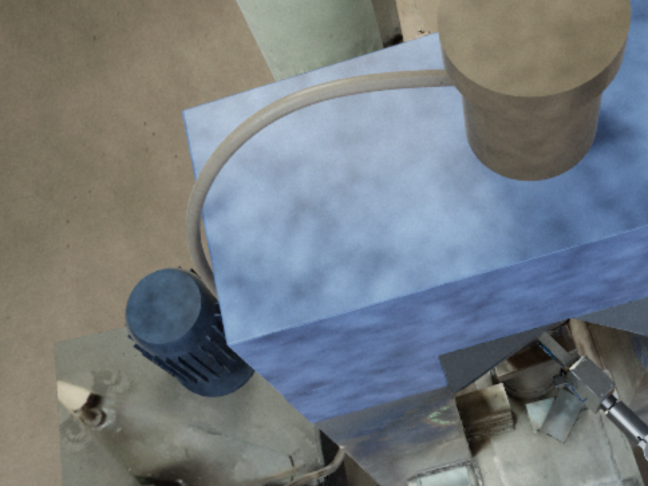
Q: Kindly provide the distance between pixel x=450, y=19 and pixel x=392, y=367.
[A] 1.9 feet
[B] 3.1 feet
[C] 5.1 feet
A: A
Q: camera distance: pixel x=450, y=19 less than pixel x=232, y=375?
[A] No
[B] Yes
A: B
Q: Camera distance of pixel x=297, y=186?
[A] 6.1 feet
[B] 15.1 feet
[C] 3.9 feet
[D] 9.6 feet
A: C
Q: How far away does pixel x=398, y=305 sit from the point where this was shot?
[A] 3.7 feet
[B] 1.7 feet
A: A
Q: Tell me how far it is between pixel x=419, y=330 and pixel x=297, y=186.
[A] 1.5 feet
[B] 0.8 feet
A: B
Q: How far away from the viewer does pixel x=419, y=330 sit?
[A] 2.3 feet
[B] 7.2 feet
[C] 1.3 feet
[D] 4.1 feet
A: D
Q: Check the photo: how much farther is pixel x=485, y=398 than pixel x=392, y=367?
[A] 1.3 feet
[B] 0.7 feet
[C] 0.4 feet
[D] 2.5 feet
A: D
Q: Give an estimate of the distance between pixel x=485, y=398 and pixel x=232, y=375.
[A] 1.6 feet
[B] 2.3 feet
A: B
